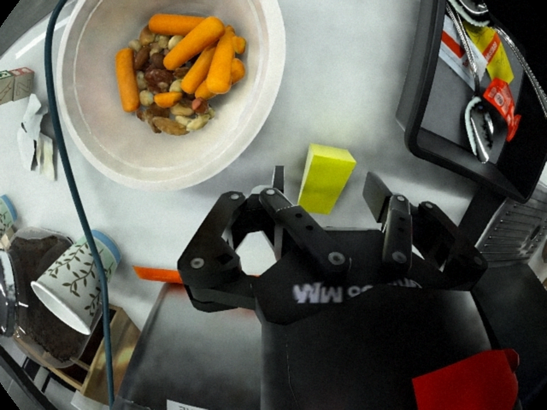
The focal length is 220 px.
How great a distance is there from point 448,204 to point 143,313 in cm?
49.4

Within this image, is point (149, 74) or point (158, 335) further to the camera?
point (158, 335)

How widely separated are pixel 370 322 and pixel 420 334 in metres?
0.01

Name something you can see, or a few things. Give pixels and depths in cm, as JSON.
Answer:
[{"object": "brown nut", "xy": [162, 122], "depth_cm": 13.9}, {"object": "yellow block", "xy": [321, 161], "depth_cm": 14.5}, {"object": "blue cable", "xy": [102, 275], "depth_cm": 18.6}, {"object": "paper cup", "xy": [67, 276], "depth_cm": 15.4}]

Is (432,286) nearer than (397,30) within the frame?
Yes

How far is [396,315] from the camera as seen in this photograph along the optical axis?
35 millimetres

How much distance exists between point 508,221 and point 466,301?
0.713 ft

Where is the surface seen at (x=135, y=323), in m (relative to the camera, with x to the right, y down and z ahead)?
(-0.295, 0.253, 0.370)

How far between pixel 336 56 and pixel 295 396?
17.3 centimetres

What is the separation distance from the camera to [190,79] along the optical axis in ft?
0.40

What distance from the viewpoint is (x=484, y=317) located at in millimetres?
126

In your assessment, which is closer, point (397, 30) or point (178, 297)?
point (397, 30)

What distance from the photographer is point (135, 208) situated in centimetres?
20.5

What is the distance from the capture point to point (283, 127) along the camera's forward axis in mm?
158

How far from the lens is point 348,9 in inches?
4.20

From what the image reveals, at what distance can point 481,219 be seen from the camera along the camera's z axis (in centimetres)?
15.7

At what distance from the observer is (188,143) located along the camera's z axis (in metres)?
0.15

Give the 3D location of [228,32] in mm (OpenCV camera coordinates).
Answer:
(-28, -107, 110)
